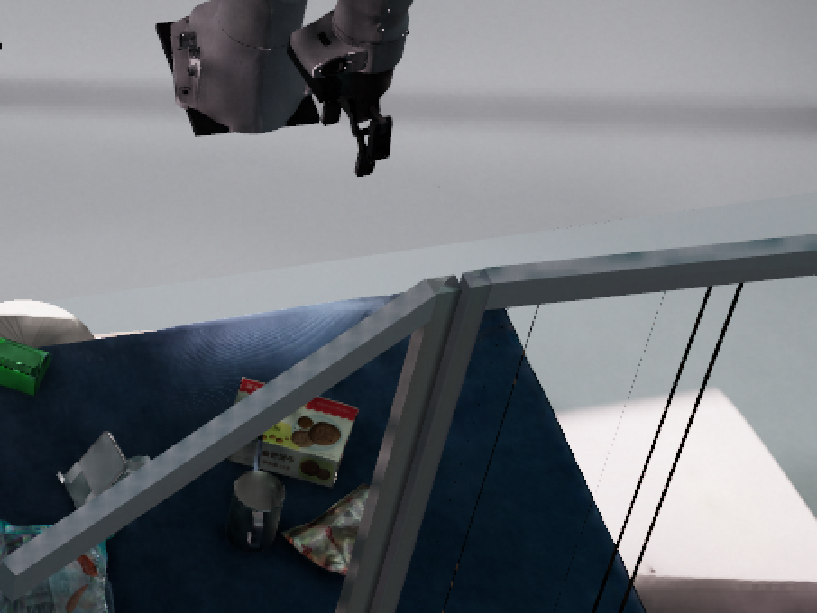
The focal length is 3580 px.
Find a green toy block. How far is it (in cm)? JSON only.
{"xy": [6, 357], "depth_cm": 452.8}
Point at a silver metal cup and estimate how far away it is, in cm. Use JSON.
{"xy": [244, 527], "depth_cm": 439.8}
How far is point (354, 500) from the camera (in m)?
4.47
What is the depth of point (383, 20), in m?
4.07
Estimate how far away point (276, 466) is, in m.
4.51
